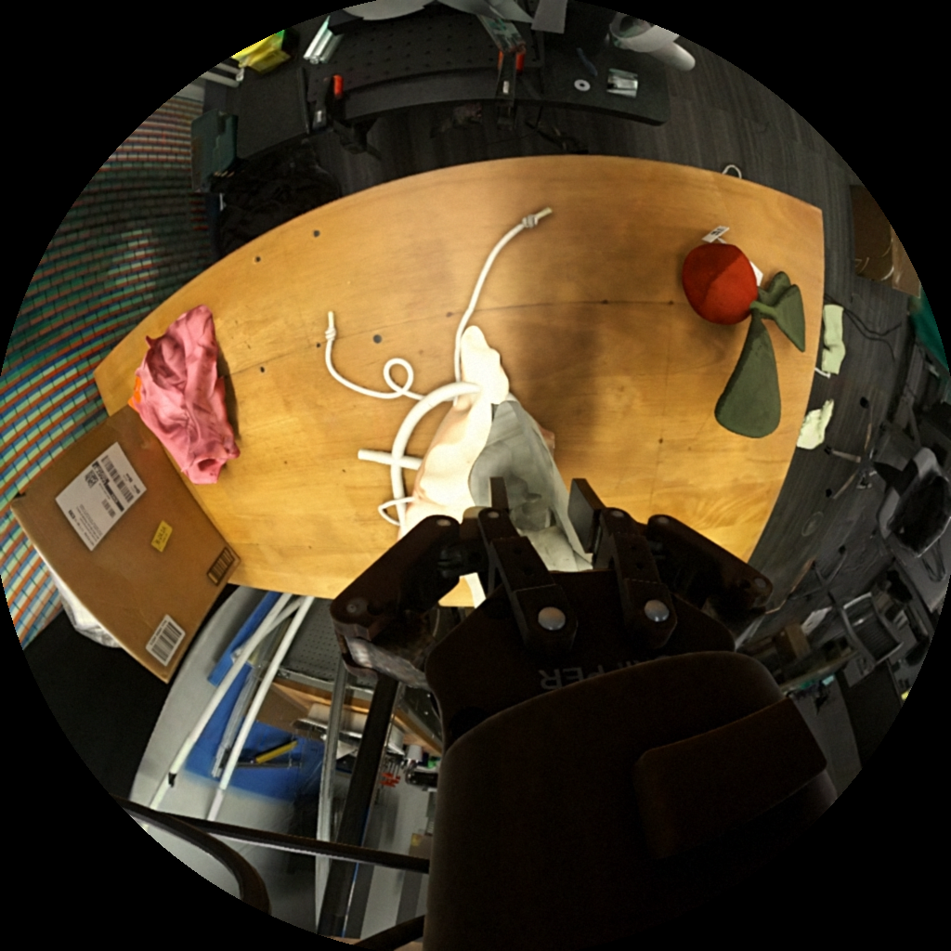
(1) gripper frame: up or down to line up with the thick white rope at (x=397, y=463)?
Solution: down
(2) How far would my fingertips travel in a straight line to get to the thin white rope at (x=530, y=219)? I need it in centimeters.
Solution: about 23.1 cm
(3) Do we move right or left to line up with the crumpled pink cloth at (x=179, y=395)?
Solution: left
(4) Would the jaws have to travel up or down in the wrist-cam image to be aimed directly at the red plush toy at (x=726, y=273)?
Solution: up
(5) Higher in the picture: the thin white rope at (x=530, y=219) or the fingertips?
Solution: the thin white rope at (x=530, y=219)
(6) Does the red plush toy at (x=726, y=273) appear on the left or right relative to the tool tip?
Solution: right
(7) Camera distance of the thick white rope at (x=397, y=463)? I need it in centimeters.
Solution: about 37.0 cm
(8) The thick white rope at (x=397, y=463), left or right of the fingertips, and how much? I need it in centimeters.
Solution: left by 12.5 cm
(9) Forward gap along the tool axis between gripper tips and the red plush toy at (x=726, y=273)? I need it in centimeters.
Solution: about 6.7 cm
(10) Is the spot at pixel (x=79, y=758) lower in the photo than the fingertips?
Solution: yes
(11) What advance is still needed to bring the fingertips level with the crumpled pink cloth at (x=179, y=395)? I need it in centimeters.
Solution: about 12.0 cm
